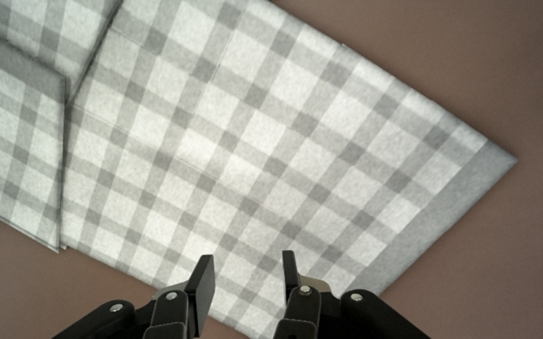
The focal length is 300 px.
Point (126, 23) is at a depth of 212 mm.
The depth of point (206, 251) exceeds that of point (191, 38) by 55 mm.
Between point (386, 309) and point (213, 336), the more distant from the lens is point (213, 336).
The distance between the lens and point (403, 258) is 242 mm.
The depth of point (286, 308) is 105 mm.
